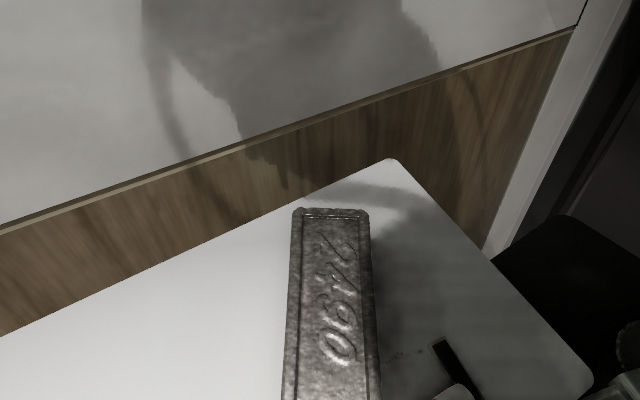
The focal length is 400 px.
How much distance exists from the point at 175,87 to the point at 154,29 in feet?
0.177

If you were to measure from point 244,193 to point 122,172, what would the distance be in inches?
5.75

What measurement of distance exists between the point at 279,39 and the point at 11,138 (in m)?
0.249

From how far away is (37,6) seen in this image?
0.283 meters

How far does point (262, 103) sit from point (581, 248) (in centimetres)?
33.3

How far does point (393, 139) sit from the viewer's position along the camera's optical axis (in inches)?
22.79

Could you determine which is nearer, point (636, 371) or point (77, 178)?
point (636, 371)

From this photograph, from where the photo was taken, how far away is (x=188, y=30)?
34.3 centimetres

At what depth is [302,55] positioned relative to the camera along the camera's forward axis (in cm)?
41.5

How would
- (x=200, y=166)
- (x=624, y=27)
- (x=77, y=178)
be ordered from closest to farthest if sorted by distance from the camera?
(x=77, y=178) → (x=200, y=166) → (x=624, y=27)

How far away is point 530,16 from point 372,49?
0.890 feet

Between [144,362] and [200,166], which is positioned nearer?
[144,362]

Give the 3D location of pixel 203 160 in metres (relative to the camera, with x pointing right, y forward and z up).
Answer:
(-0.129, 0.439, 0.044)

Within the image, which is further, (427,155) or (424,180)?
(424,180)

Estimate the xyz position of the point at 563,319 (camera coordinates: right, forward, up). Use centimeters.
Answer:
(18.2, 29.6, -8.9)

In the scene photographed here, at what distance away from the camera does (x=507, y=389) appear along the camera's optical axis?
0.747 ft

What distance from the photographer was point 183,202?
18.07 inches

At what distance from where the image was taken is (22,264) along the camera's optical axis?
1.331 feet

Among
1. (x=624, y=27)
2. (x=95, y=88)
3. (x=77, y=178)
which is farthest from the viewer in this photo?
(x=624, y=27)

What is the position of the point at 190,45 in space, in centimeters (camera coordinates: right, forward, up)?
(-11.5, 35.2, 13.7)

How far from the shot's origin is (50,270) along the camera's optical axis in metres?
0.427

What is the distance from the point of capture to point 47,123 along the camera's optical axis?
33.4 cm

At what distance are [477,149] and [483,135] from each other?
0.097 ft
